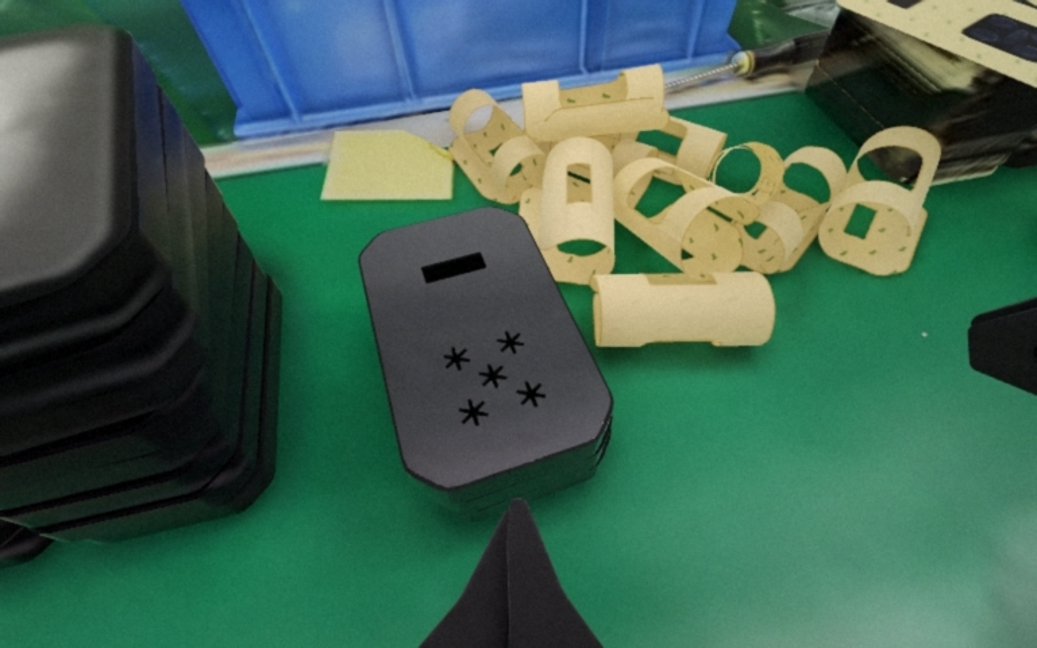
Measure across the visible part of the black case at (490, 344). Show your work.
Physical size ≈ 9.0 cm
Opposite edges: (383, 380), (572, 317)
Size in pixels = sqrt((572 - 383)^2 + (380 - 317)^2) = 199 px
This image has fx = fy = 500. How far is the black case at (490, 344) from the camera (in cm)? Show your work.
Depth = focal length * physical size / size in pixels = 500 * 9.0 / 199 = 22.6 cm
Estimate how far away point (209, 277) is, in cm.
20.8
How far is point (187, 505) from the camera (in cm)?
21.0
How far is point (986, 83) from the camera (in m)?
0.297
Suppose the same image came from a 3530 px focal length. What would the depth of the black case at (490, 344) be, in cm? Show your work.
Depth = focal length * physical size / size in pixels = 3530 * 9.0 / 199 = 159.6 cm
